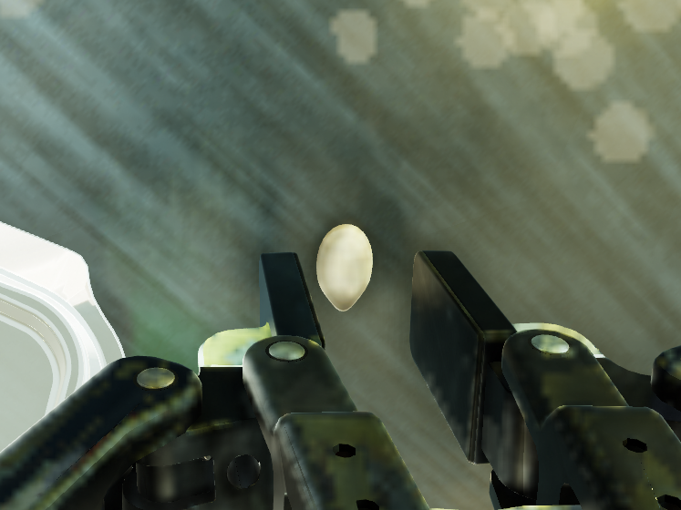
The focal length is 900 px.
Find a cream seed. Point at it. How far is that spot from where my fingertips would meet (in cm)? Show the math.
Where the fingertips would meet: at (353, 297), depth: about 16.9 cm
Cream seed: at (344, 256), depth: about 17.9 cm
Forward = object depth - fingertip depth = 17.9 - 16.9 = 1.0 cm
Right of the fingertips: about 0.0 cm
Down from the fingertips: about -0.7 cm
Distance = sqrt(forward^2 + right^2 + down^2) = sqrt(1.0^2 + 0.0^2 + (-0.7)^2) = 1.2 cm
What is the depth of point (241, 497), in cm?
11.9
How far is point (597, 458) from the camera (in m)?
0.091
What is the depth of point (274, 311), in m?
0.141
